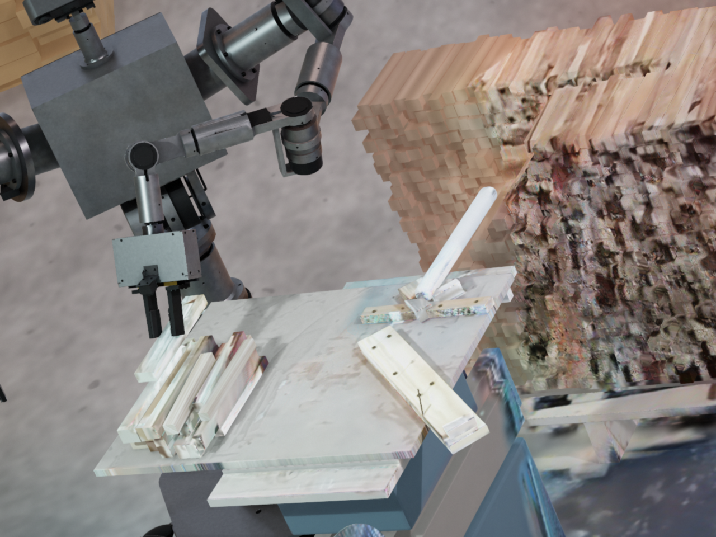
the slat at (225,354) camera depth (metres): 4.47
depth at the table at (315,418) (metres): 4.33
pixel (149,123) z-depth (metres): 4.81
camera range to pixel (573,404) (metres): 5.42
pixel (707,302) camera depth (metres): 5.23
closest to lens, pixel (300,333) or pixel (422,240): pixel (300,333)
